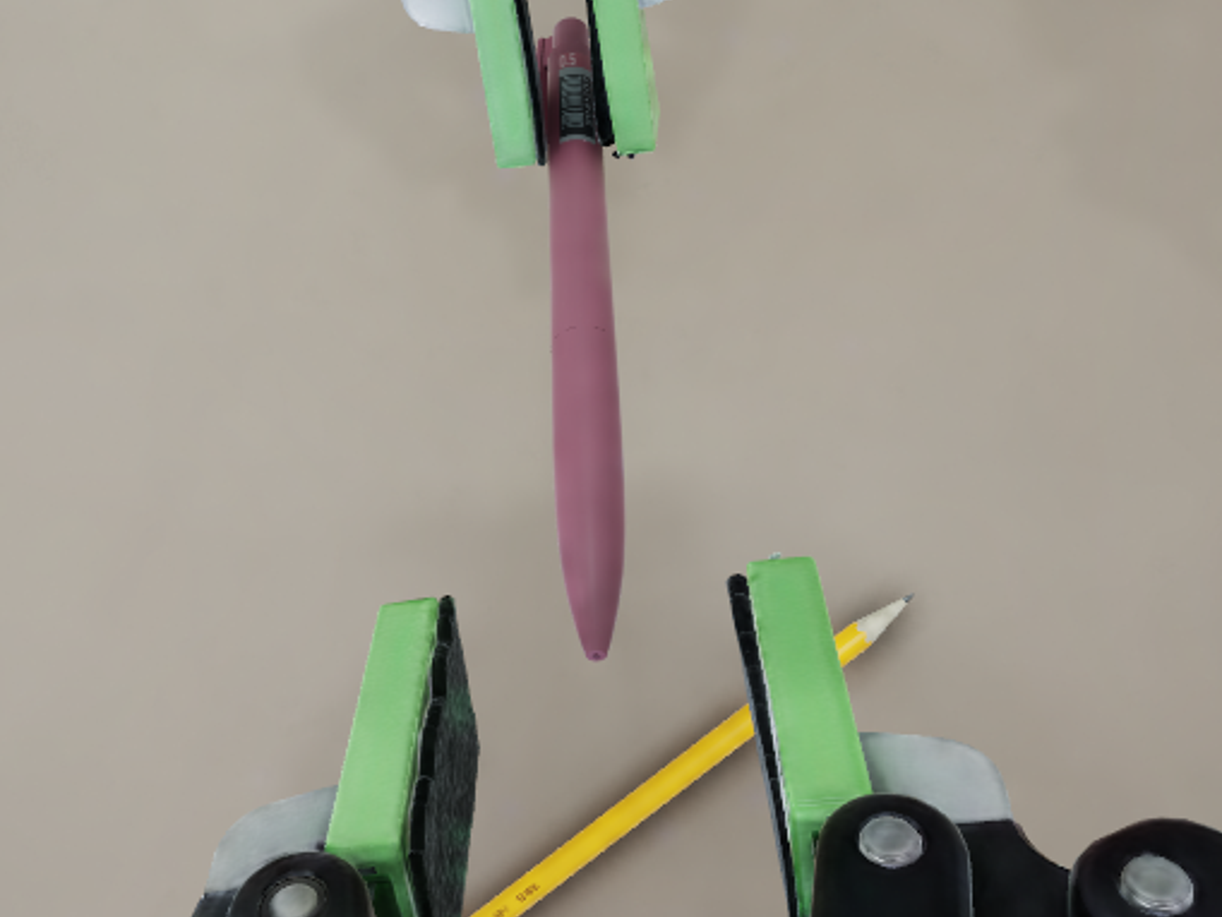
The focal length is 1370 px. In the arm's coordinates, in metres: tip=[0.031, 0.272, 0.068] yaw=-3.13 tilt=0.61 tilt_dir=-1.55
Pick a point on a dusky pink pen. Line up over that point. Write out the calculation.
Dusky pink pen: pixel (596, 421)
Going straight down, the gripper lands at: (611, 641)
Error right in the picture ≈ 0.000 m
Error up in the picture ≈ 0.029 m
Picture right, in the arm's axes = (cos(yaw), sin(yaw)) = (cos(-3.13), sin(-3.13)) = (-1.000, -0.012)
Picture up, in the arm's axes = (-sin(yaw), cos(yaw)) = (0.012, -1.000)
Move = error right * picture right + error up * picture up = 0.000 * (-1.000, -0.012) + 0.029 * (0.012, -1.000) = (0.000, -0.029) m
New position = tip + move = (0.031, 0.272) + (0.000, -0.029) = (0.031, 0.243) m
Length of the move = sqrt(0.000^2 + (-0.029)^2) = 0.029 m
Lined up before the move (within 0.02 m)? 0.029 >= 0.02, so no
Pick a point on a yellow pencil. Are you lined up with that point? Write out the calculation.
Yellow pencil: pixel (611, 819)
Going straight down, the gripper lands at: (611, 641)
Error right in the picture ≈ -0.023 m
Error up in the picture ≈ -0.057 m
Picture right, in the arm's axes = (cos(yaw), sin(yaw)) = (cos(-3.13), sin(-3.13)) = (-1.000, -0.012)
Picture up, in the arm's axes = (-sin(yaw), cos(yaw)) = (0.012, -1.000)
Move = error right * picture right + error up * picture up = -0.023 * (-1.000, -0.012) + (-0.057) * (0.012, -1.000) = (0.022, 0.057) m
New position = tip + move = (0.031, 0.272) + (0.022, 0.057) = (0.053, 0.329) m
Length of the move = sqrt(0.022^2 + 0.057^2) = 0.061 m
Lined up (within 0.02 m)? 0.061 >= 0.02, so no
